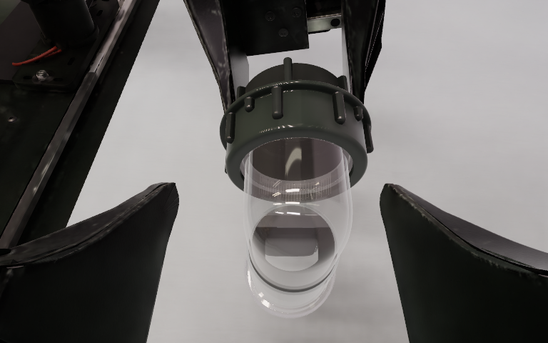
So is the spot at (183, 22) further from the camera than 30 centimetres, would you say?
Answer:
yes
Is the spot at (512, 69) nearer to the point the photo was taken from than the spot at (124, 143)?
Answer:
no
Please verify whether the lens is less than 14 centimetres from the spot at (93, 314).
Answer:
yes
